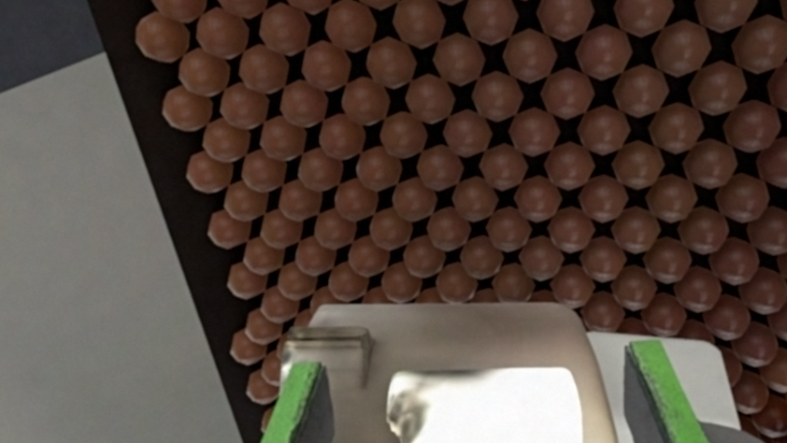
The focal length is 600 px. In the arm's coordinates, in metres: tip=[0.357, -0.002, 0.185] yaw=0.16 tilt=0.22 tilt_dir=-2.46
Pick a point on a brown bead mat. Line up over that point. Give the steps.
Brown bead mat: pixel (732, 3)
Going straight down, the gripper lands at: (516, 182)
Error right in the image ~ 0.071 m
Error up in the image ~ 0.072 m
Image right, in the arm's axes = (cos(yaw), sin(yaw)) = (cos(0.16), sin(0.16)) = (0.987, 0.159)
Image up, in the arm's axes = (-sin(yaw), cos(yaw)) = (-0.159, 0.987)
Move = error right * image right + error up * image up = 0.071 * (0.987, 0.159) + 0.072 * (-0.159, 0.987) = (0.059, 0.082) m
Target = tip + move = (0.357, -0.002) + (0.059, 0.082) = (0.416, 0.080) m
Distance to move = sqrt(0.059**2 + 0.082**2) = 0.101 m
Lined up before the move (within 0.02 m)? 0.101 >= 0.02, so no
